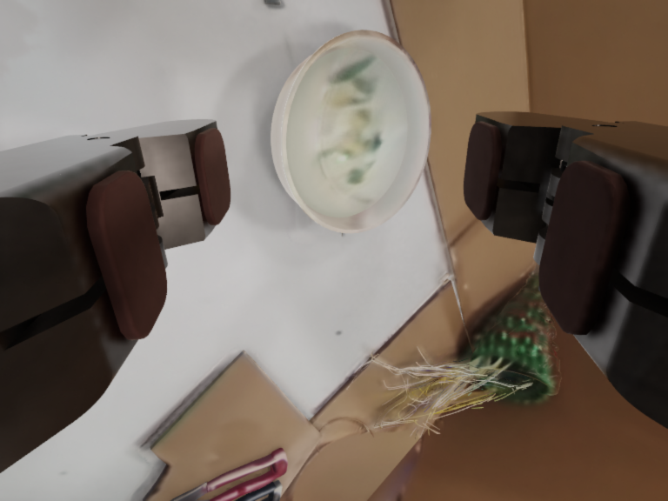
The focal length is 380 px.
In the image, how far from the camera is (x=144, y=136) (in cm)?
10.4

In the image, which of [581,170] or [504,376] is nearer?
[581,170]

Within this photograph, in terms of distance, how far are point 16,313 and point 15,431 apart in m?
0.02

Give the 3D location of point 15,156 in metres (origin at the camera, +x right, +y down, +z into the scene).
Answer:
(-0.060, -0.018, 0.071)

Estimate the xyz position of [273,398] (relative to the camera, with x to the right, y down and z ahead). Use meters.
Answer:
(-0.050, 0.123, 0.312)

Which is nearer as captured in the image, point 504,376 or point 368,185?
point 368,185

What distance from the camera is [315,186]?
0.815 ft

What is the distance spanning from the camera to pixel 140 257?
0.234 ft

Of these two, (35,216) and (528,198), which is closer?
(35,216)

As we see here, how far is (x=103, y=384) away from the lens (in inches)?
2.43

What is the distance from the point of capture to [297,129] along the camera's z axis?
230 mm

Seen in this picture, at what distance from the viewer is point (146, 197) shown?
0.08 metres

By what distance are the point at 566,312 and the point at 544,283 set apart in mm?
12

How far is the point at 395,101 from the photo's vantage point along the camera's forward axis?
271 mm

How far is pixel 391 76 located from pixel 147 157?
210 millimetres

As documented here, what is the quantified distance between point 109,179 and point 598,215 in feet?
0.27

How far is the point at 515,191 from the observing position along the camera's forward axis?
0.361 feet
